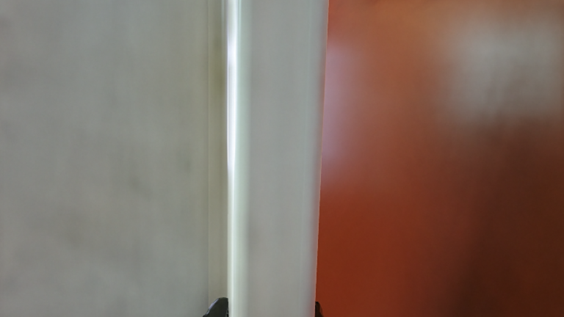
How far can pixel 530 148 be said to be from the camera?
0.102 meters

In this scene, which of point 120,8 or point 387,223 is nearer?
point 120,8

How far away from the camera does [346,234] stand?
6.42 inches

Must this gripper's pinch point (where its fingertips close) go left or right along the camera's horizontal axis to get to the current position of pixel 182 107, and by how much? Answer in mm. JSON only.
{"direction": "left", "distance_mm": 23}

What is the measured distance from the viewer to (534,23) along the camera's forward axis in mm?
103

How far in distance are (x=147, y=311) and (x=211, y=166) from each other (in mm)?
50

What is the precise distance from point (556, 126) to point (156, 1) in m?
0.114

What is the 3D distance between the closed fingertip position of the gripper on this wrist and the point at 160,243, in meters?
0.036

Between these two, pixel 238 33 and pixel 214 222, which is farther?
pixel 214 222

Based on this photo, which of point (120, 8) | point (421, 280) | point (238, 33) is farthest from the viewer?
point (421, 280)

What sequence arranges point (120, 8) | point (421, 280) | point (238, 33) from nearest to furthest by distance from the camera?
1. point (238, 33)
2. point (120, 8)
3. point (421, 280)

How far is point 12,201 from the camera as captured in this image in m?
0.102

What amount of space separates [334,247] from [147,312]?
9.2 centimetres

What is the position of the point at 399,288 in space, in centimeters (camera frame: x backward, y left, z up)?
(-13.6, -4.6, -5.1)

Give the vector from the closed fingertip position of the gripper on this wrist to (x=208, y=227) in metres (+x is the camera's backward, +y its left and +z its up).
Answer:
(-0.004, 0.017, 0.023)

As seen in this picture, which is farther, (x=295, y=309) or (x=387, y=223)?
(x=387, y=223)

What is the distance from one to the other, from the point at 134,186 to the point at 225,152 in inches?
1.13

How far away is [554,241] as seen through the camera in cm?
9.5

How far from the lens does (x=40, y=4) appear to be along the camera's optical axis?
0.306ft

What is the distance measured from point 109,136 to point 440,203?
0.362 ft

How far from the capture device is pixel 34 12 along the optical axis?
9.4 centimetres

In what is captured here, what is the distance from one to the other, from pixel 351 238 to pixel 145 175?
0.324 feet

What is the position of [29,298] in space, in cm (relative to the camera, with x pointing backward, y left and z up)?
(-10.7, 7.7, -4.3)

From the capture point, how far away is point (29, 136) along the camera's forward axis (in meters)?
0.099

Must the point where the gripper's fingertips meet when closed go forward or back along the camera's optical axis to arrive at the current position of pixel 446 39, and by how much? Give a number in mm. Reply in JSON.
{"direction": "forward", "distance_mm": 30}

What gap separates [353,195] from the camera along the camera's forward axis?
0.161 metres

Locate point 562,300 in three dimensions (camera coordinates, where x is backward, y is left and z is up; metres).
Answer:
(-0.093, -0.074, -0.038)
